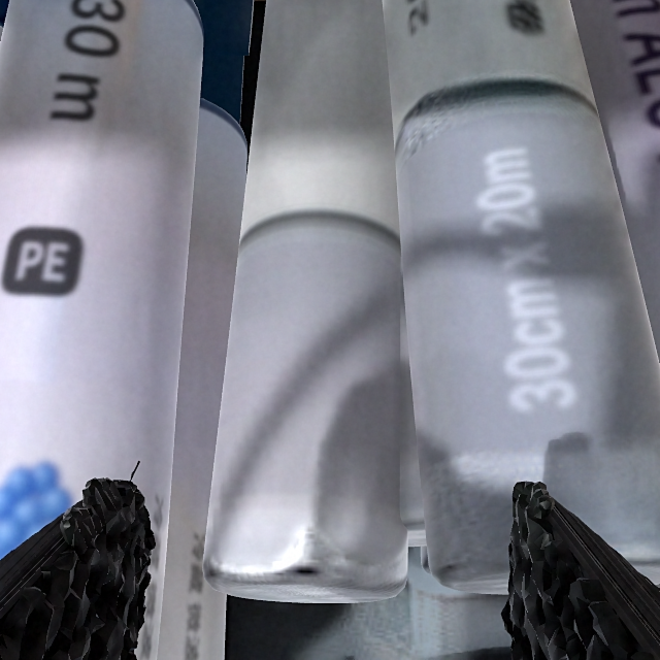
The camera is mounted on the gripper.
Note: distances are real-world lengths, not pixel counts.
the point at (338, 483) → the point at (33, 130) length: 4 inches.
range the point at (552, 304) to the point at (626, 25): 4 inches.
the point at (510, 30) camera depth: 6 inches.
